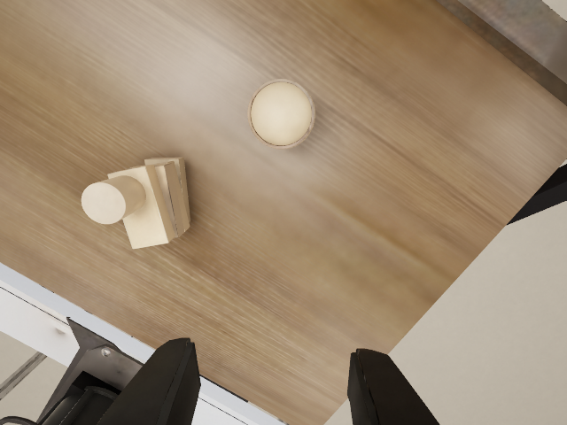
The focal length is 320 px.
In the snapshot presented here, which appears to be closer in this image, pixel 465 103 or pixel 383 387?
pixel 383 387

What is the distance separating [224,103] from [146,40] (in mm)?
79

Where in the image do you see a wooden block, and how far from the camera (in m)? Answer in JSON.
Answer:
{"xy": [143, 231], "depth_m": 0.245}

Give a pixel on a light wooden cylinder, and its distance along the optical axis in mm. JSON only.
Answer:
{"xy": [115, 207], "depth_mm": 208}

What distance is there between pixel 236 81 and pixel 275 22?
55mm

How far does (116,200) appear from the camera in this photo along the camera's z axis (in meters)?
0.207

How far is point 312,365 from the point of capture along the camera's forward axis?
0.343 m

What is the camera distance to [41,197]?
11.91 inches

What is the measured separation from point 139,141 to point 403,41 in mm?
239

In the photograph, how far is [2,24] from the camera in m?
0.264

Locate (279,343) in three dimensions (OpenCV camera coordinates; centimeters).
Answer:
(-0.4, 13.9, 33.7)

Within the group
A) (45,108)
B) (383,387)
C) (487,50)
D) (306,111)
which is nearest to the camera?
(383,387)

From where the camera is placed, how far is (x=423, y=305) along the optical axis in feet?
1.053

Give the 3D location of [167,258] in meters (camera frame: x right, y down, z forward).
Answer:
(-0.114, 0.046, 0.315)

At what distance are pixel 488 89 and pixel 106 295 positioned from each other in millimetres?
403

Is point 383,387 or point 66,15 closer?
point 383,387

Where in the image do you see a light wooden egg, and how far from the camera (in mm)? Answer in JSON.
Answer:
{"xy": [290, 108], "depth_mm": 202}

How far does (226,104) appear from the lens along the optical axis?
27.6 centimetres

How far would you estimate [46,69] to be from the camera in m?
0.272

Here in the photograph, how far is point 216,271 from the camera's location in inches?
12.50
